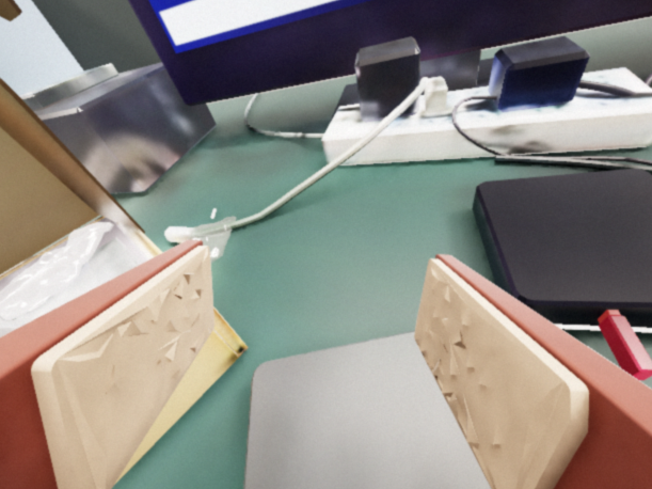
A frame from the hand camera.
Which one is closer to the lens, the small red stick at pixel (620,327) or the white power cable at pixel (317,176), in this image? The small red stick.
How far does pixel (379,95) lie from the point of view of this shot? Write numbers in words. Two hundred seventy-seven millimetres.
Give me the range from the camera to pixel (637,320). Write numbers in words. One hundred thirty-six millimetres.
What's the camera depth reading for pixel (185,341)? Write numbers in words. Fifty-three millimetres.
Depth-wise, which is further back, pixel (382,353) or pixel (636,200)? Pixel (636,200).
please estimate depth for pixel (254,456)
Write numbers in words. One hundred eighteen millimetres.
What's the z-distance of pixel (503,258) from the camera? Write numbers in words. One hundred sixty millimetres.
